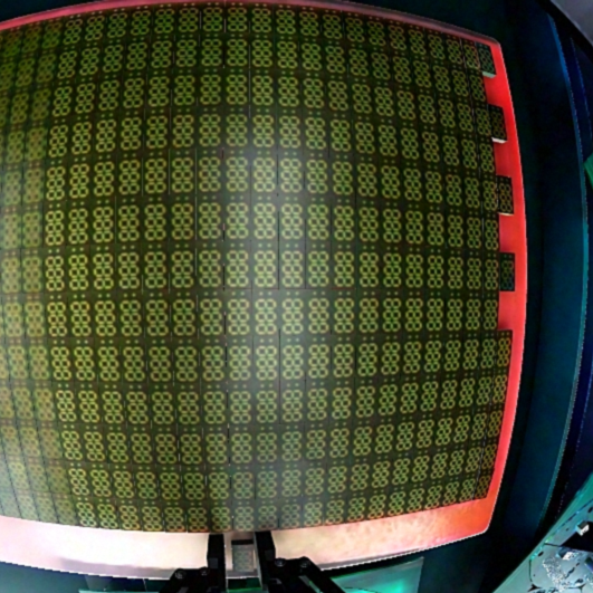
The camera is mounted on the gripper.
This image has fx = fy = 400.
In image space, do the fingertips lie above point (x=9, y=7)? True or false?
False.
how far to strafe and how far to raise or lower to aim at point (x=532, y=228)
Translate 6.8 inches right and 6.2 inches up.
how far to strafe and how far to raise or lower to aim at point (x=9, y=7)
Translate 5.2 inches left and 11.4 inches up.
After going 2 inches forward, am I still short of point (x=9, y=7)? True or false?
false
